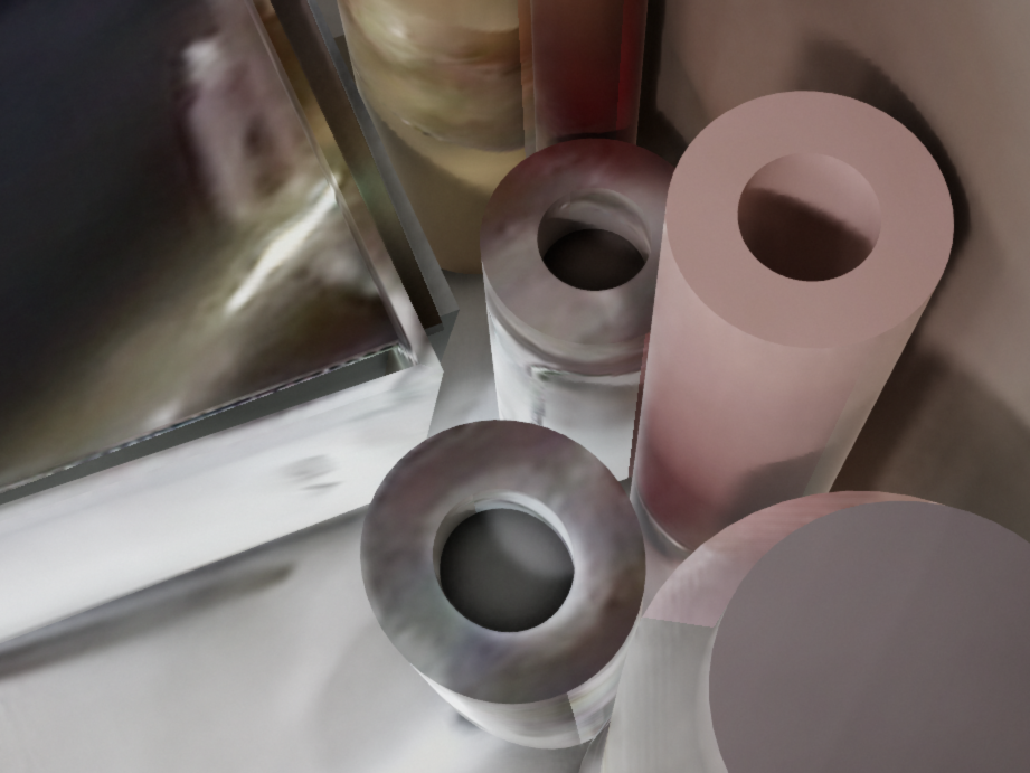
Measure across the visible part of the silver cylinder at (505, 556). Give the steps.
True span ≈ 5.2 cm
Endpoints: (458, 712), (546, 427)
Span in the image = sqrt((546 - 458)^2 + (712 - 427)^2) = 298 px
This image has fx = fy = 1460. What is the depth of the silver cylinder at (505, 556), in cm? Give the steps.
Depth = focal length * true span / span in the image = 1460 * 5.2 / 298 = 25.5 cm
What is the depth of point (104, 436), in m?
0.26
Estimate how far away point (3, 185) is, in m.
0.27
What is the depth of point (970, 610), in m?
0.15
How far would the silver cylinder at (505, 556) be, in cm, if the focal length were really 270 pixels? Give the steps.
Depth = focal length * true span / span in the image = 270 * 5.2 / 298 = 4.7 cm
